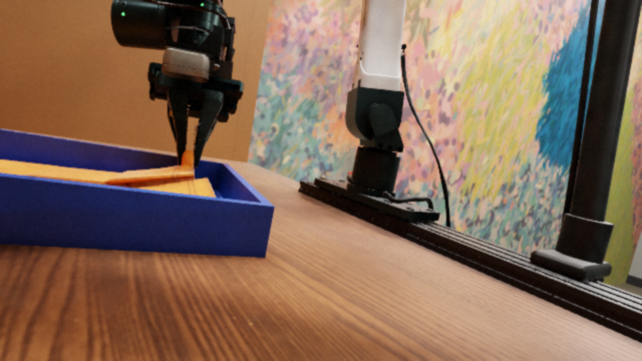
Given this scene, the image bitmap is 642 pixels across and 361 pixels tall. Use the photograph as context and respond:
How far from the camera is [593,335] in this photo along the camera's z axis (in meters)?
0.242

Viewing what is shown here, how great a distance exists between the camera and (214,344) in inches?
5.94

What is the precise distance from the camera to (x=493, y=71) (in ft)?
5.555

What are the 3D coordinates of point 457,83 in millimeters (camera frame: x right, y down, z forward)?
(595, -421, 1563)

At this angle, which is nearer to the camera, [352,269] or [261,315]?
[261,315]

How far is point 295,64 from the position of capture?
3.612 ft

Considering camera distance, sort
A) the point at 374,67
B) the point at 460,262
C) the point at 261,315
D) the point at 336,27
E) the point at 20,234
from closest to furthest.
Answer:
the point at 261,315 < the point at 20,234 < the point at 460,262 < the point at 374,67 < the point at 336,27

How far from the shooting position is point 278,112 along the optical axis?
1101 millimetres

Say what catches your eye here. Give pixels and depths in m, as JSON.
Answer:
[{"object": "box", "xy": [143, 218], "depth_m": 0.227}]

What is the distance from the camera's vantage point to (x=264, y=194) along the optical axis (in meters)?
0.530

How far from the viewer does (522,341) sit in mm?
212

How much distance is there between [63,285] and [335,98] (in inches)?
43.37

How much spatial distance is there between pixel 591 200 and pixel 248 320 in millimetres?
322

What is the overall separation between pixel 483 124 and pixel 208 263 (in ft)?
5.758

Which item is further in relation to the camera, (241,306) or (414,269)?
(414,269)

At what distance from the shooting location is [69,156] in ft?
1.301

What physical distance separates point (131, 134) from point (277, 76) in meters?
0.456

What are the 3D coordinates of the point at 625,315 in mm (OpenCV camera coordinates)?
(215, 95, 254)
